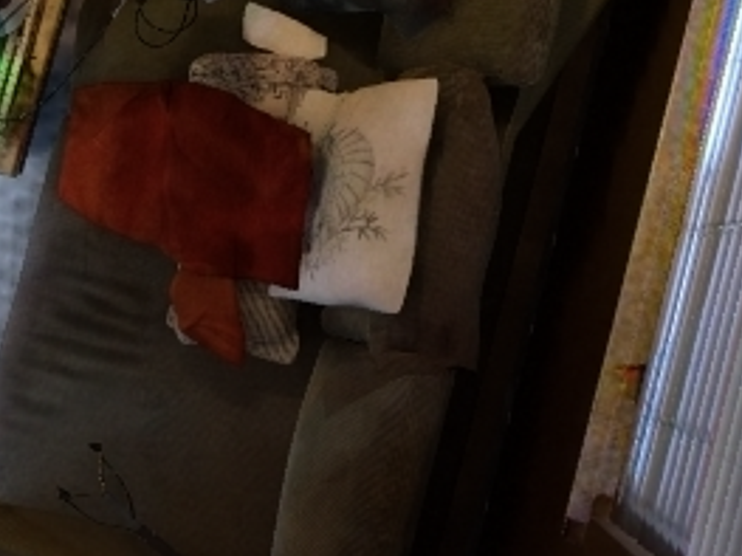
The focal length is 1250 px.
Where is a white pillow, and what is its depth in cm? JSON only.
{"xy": [379, 182], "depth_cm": 216.0}
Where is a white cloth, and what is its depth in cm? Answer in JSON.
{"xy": [300, 43], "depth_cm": 261.4}
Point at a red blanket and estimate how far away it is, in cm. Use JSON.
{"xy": [224, 224], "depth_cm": 240.7}
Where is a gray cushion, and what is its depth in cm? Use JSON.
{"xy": [368, 472], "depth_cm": 209.5}
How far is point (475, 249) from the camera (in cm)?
217.8
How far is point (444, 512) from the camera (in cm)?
265.2
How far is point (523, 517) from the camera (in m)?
2.516
